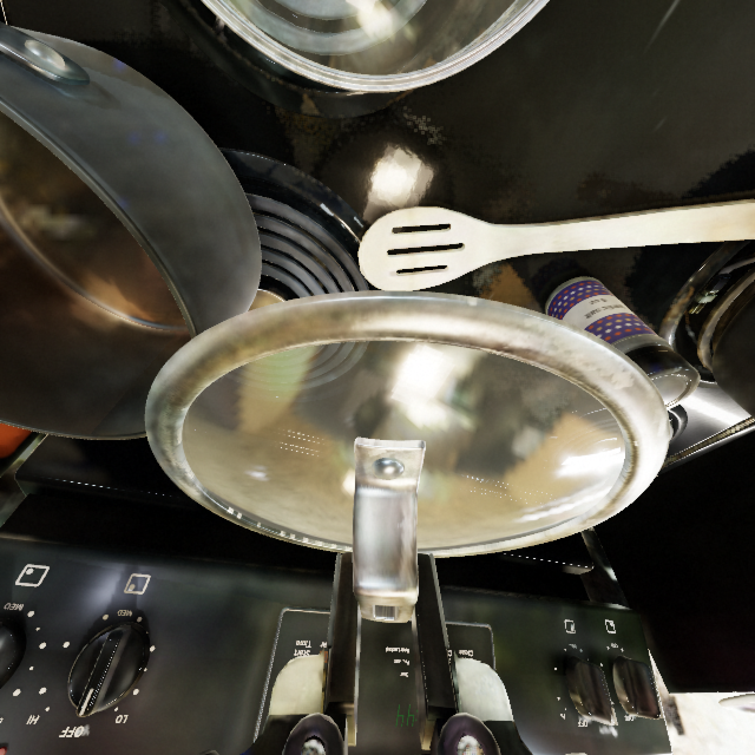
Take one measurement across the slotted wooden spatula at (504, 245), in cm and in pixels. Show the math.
Actual size: about 24.0 cm
Edge pixels: (358, 249), (692, 242)
Size in the image = sqrt((692 - 358)^2 + (249 - 242)^2) = 334 px
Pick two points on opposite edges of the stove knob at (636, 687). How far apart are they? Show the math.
Actual size: about 4.2 cm
Edge pixels: (617, 693), (654, 683)
Size in the image = sqrt((654 - 617)^2 + (693 - 683)^2) = 38 px
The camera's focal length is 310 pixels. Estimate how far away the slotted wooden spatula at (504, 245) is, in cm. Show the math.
Distance from the camera = focal length * actual size / size in the image = 310 * 24.0 / 334 = 22.3 cm
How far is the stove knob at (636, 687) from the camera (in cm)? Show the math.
Distance from the camera = focal length * actual size / size in the image = 310 * 4.2 / 38 = 34.3 cm
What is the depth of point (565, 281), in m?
0.253
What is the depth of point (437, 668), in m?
0.073
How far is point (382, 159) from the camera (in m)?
0.196
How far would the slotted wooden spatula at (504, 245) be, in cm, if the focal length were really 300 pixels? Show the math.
Distance from the camera = focal length * actual size / size in the image = 300 * 24.0 / 334 = 21.6 cm
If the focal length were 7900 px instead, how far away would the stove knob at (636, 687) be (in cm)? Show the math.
Distance from the camera = focal length * actual size / size in the image = 7900 * 4.2 / 38 = 873.2 cm
